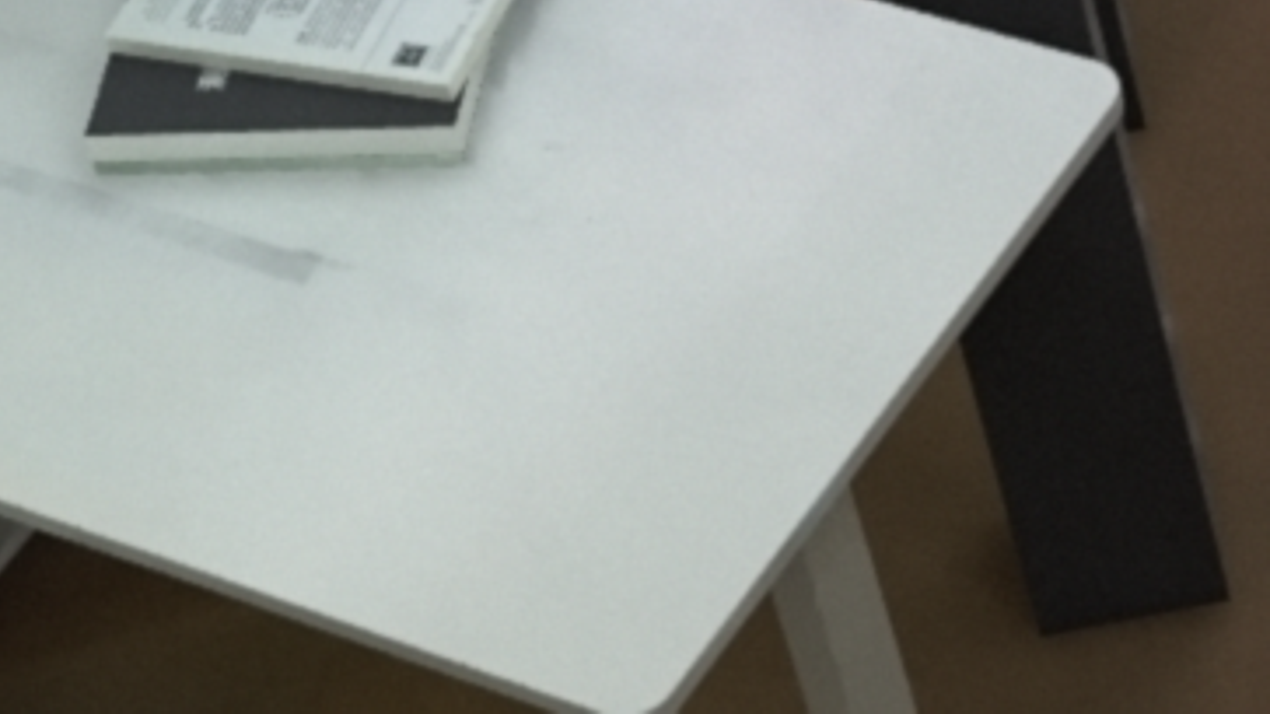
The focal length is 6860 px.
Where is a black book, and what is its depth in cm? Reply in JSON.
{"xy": [145, 127], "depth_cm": 448.9}
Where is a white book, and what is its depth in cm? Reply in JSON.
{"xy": [404, 12], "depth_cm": 449.0}
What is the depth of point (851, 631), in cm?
439.8
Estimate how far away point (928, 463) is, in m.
5.132
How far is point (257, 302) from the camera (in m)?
4.403
